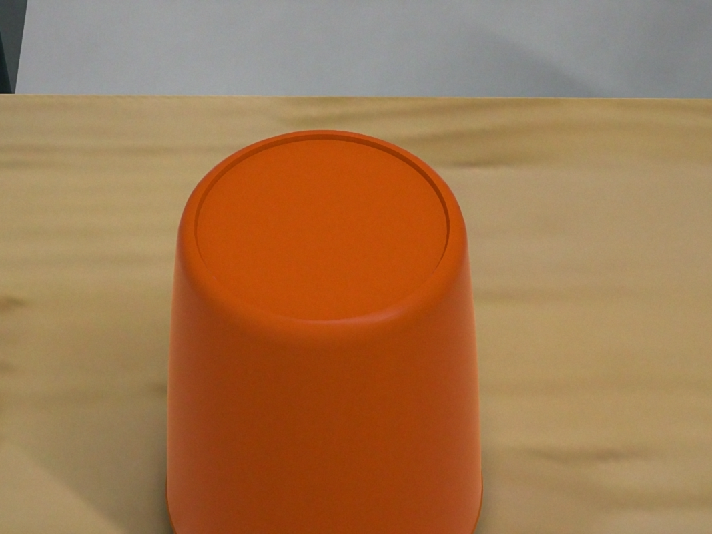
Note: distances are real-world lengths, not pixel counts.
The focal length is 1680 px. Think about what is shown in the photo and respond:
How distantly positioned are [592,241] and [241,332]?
0.153 m

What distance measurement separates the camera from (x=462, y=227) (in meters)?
0.313

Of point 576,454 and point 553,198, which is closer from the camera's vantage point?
point 576,454

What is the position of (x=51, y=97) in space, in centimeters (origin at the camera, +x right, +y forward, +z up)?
(-8.4, 46.2, 4.6)

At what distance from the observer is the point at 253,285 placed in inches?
11.90

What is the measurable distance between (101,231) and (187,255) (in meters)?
0.127

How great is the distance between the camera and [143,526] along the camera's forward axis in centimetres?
36.9

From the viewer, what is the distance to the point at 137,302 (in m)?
0.413

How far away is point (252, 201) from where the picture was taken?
31.6 cm

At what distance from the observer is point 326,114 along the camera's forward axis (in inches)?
18.03

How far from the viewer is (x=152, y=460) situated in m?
0.381

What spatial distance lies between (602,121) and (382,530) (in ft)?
0.545

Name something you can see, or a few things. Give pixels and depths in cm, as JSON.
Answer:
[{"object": "orange cup", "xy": [264, 378], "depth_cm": 30.3}]

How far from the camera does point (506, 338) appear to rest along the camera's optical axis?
15.98 inches

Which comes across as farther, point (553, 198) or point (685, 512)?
point (553, 198)

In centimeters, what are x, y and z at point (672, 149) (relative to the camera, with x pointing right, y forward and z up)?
(8.5, 45.0, 3.1)

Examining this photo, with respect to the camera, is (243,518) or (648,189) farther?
(648,189)

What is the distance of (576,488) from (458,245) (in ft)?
0.301
